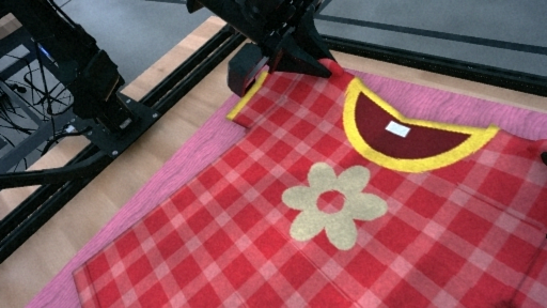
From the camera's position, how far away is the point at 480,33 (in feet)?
6.042

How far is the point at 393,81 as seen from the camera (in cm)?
41.9

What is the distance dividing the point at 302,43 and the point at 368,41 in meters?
1.839

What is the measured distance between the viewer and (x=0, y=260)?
1.804ft

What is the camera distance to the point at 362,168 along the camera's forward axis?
348 millimetres

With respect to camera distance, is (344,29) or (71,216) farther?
(344,29)

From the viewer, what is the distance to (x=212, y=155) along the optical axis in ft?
1.408

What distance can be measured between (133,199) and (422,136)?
1.157 feet

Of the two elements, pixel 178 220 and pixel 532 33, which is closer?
pixel 178 220

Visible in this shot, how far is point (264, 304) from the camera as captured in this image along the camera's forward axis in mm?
291

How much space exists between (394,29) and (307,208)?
2.065m

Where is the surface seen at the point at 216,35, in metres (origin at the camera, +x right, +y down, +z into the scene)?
(-0.138, -0.285, 0.792)

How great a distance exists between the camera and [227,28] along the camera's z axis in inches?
30.97

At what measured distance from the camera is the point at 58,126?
1.763 m

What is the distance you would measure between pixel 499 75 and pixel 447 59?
0.080 m

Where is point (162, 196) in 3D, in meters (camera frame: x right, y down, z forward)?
(-0.138, 0.053, 0.410)

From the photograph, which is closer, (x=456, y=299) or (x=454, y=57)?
(x=456, y=299)
